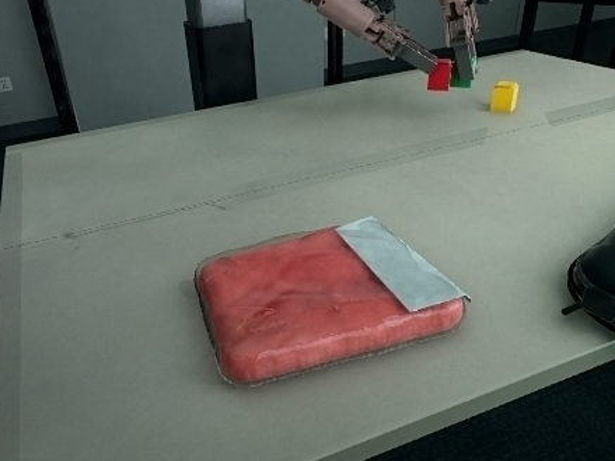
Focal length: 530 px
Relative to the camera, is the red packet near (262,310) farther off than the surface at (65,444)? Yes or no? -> yes
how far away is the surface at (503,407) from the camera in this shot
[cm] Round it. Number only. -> 140
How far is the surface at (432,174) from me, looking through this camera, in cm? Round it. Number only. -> 73
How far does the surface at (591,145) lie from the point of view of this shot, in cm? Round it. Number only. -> 79
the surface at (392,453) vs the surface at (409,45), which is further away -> surface at (392,453)
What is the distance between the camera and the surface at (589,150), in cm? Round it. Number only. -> 78
